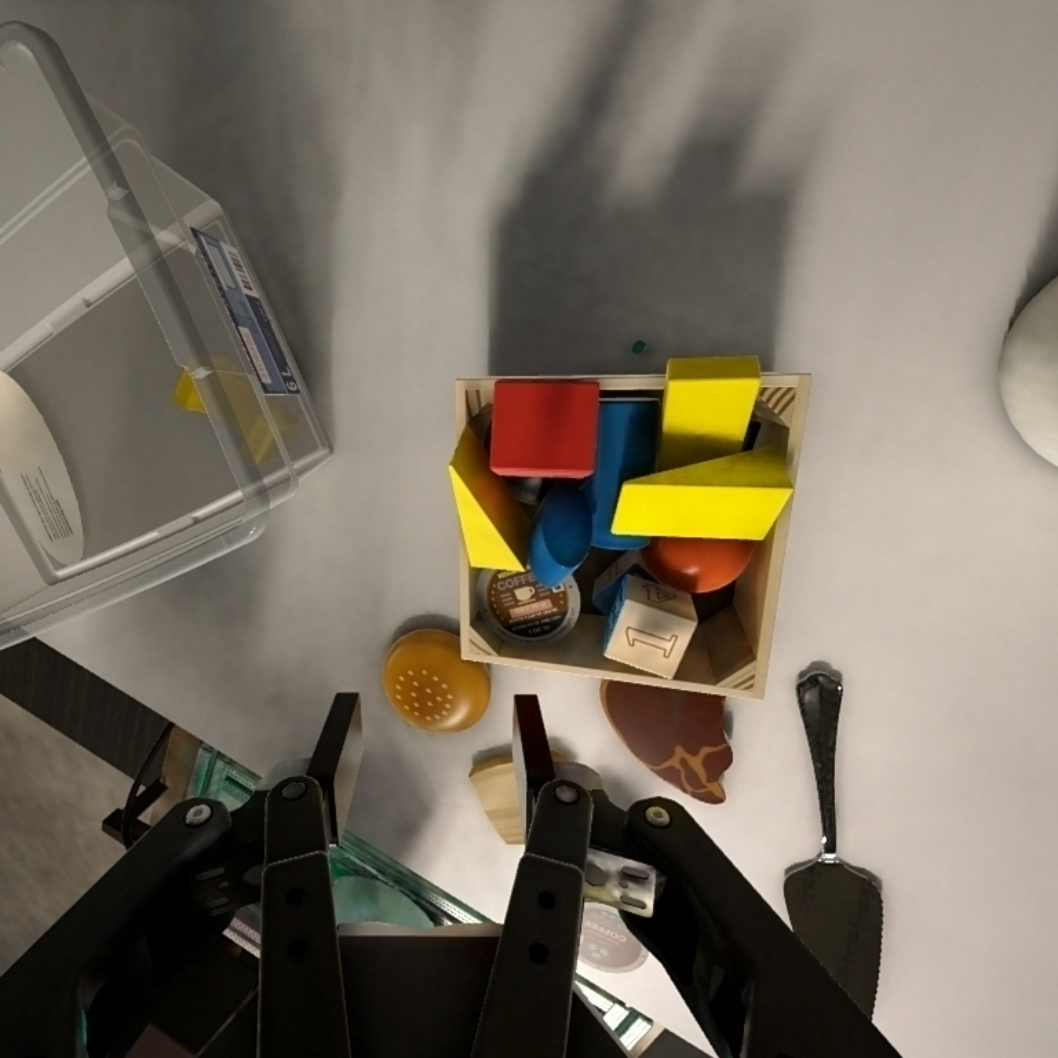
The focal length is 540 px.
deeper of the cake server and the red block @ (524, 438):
cake server
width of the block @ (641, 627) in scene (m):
0.039
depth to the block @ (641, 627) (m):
0.228
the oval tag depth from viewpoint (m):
0.385
